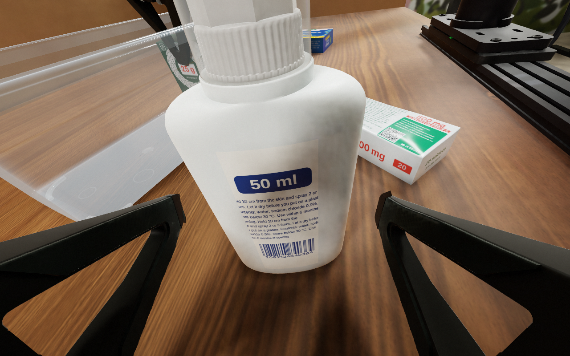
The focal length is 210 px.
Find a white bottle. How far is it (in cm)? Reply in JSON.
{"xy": [314, 114], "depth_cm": 5.2}
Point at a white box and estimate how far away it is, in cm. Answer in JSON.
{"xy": [397, 154], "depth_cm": 14.8}
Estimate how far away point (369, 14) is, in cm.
68.8
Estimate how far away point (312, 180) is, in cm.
6.7
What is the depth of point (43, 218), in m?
0.170
